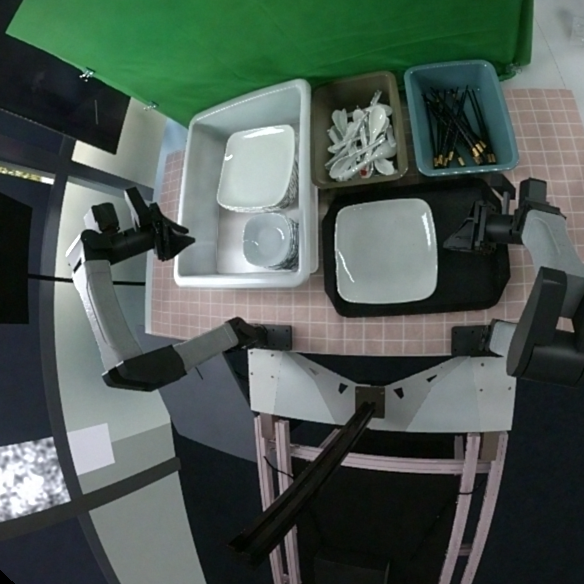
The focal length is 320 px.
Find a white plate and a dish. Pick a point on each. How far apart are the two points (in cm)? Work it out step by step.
White plate: pixel (371, 235), depth ≈ 74.6 cm
Dish: pixel (269, 233), depth ≈ 75.0 cm
Offset across the image ≈ 24.5 cm
Depth offset = 75.0 - 74.6 = 0.4 cm
Straight-line distance = sqrt(offset across the image^2 + depth offset^2) = sqrt(24.5^2 + 0.4^2) = 24.5 cm
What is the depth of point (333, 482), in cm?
74.5
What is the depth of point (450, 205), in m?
0.694
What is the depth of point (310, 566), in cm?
71.5
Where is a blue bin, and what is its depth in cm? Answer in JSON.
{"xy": [498, 132], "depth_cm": 62.8}
